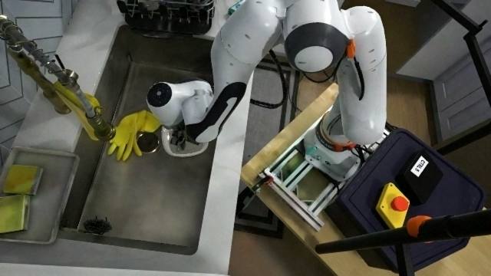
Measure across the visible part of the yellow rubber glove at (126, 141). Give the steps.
Actual size ≈ 21.7 cm
Endpoints: (116, 159), (146, 111)
Size in pixels = √((146 − 116)² + (159 − 111)²) = 57 px
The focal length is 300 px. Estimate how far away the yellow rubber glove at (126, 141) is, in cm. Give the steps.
Distance = focal length × actual size ÷ size in pixels = 300 × 21.7 ÷ 57 = 114.2 cm
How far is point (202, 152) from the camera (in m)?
1.14
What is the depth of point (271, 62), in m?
2.21
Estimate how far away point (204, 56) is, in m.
1.17
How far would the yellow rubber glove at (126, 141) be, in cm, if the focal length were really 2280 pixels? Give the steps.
Distance = focal length × actual size ÷ size in pixels = 2280 × 21.7 ÷ 57 = 868.0 cm
